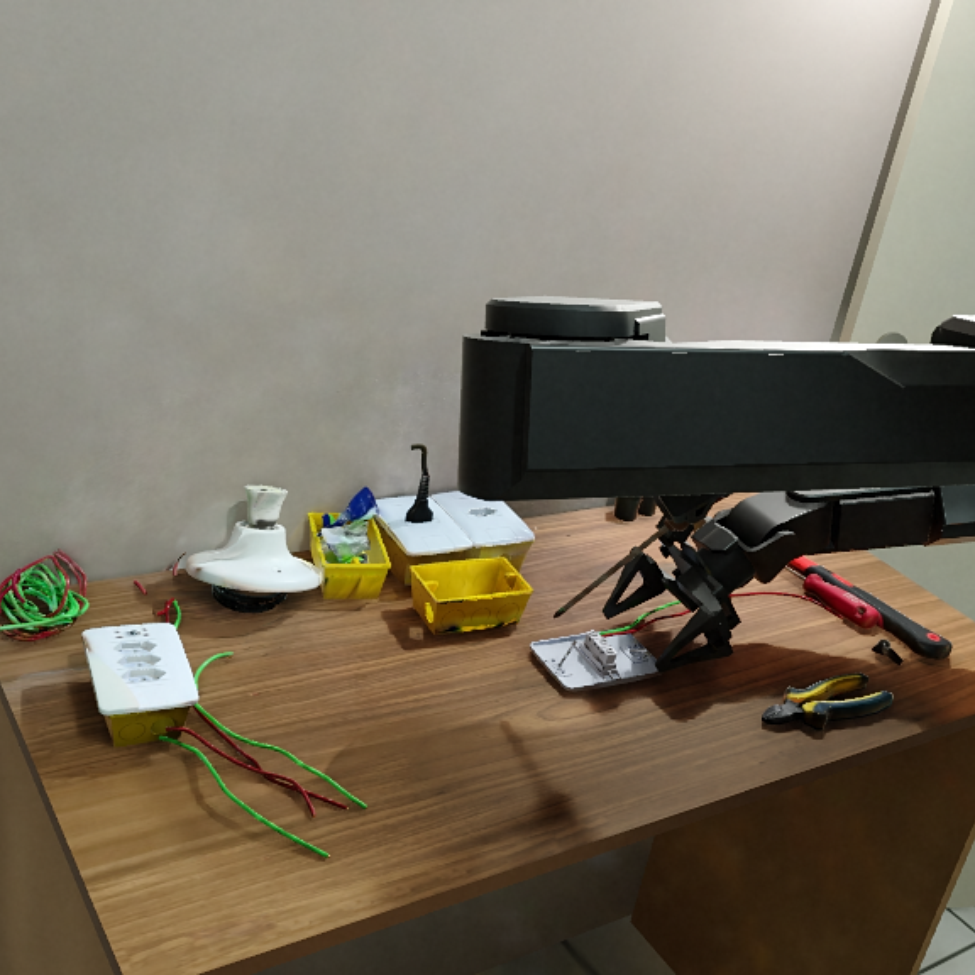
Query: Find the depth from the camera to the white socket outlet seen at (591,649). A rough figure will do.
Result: approximately 1.3 metres
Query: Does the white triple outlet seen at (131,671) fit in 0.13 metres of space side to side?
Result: yes
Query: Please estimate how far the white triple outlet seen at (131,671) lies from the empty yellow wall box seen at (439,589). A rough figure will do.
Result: approximately 0.4 metres
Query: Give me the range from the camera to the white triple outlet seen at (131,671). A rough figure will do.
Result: approximately 1.1 metres
